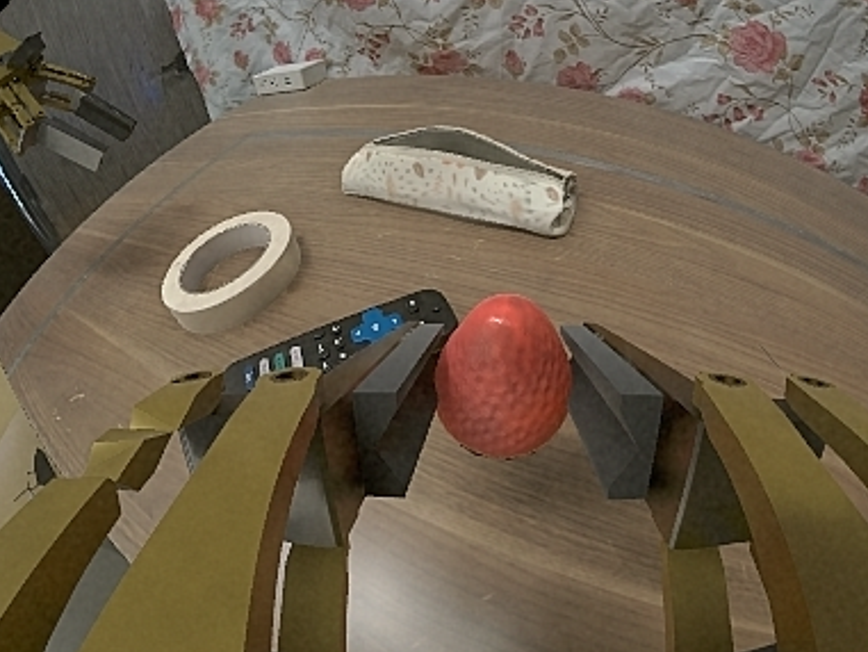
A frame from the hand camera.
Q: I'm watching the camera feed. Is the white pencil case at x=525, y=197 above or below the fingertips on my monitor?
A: Above.
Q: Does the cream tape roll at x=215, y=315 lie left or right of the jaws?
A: Left.
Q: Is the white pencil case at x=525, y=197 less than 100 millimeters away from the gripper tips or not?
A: No.
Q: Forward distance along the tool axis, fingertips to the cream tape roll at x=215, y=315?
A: 106 millimeters.
